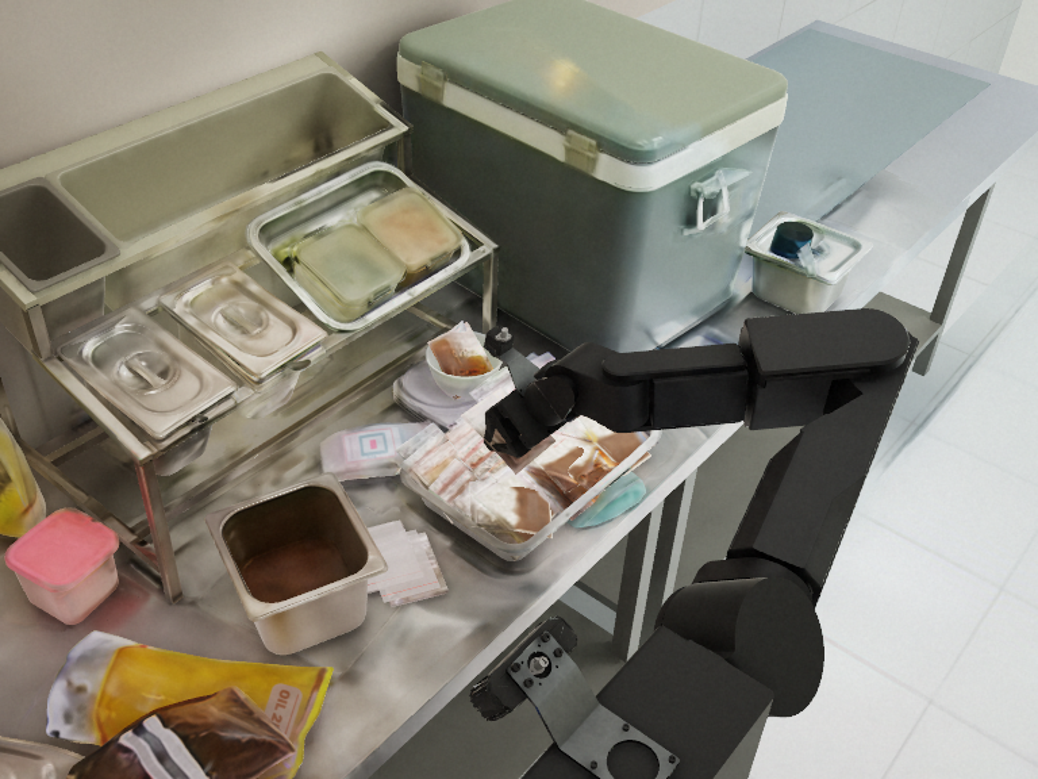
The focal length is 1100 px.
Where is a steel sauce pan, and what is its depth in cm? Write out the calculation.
Location: (281, 551)
Opposite edges: (273, 491), (337, 635)
Apparent size = √((337 − 273)² + (635 − 491)²) = 158 px
Actual size ≈ 18.3 cm
Depth = focal length × actual size / apparent size = 1100 × 18.3 / 158 = 127.4 cm
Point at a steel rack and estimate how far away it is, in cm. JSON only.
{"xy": [119, 135], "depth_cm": 134.5}
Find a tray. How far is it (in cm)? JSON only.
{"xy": [415, 487], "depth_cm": 137.4}
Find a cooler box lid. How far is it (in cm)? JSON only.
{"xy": [592, 93], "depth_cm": 151.3}
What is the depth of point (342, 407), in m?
1.508
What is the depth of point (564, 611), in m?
2.147
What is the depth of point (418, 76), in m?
1.626
